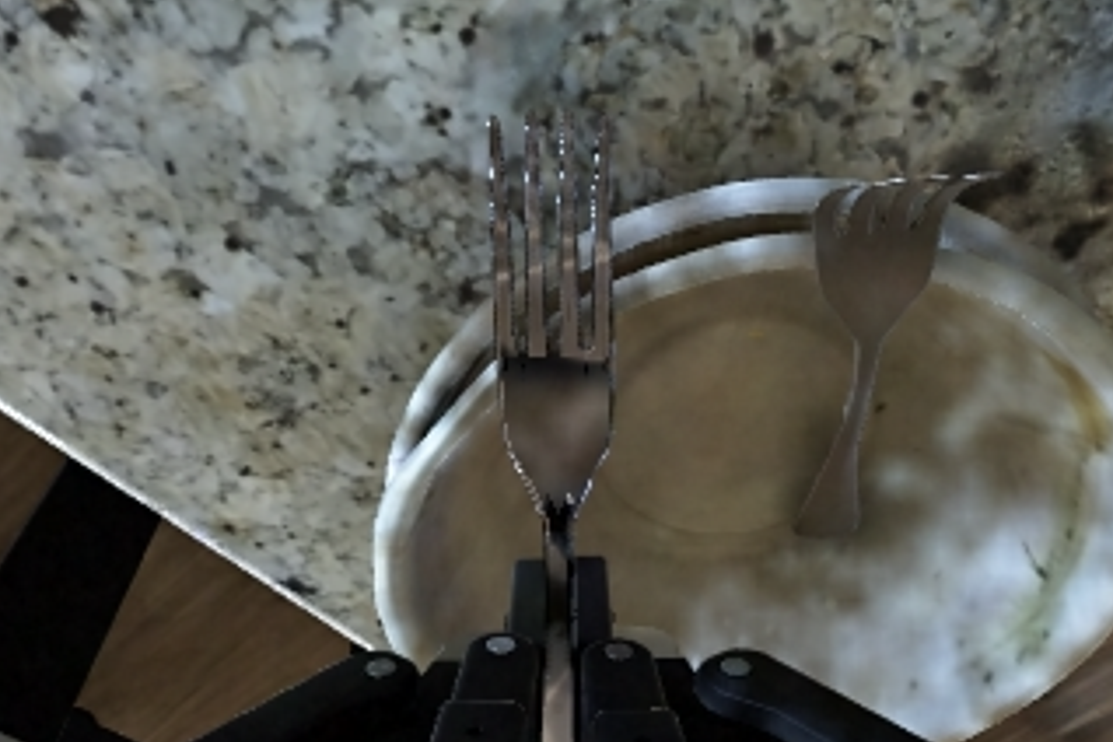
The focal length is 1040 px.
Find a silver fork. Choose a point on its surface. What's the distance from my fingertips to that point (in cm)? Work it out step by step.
Where the fingertips would meet: pixel (559, 603), depth ≈ 21.4 cm
Silver fork: pixel (561, 414), depth ≈ 20.3 cm
Forward = object depth − fingertip depth = 20.3 − 21.4 = -1.1 cm
Right of the fingertips ≈ 0.1 cm
Down from the fingertips ≈ -3.9 cm
Straight-line distance = √(forward² + right² + down²) = √((-1.1)² + 0.1² + (-3.9)²) = 4.1 cm
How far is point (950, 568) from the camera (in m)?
0.325
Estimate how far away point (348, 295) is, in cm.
31.3
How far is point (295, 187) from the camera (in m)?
0.295
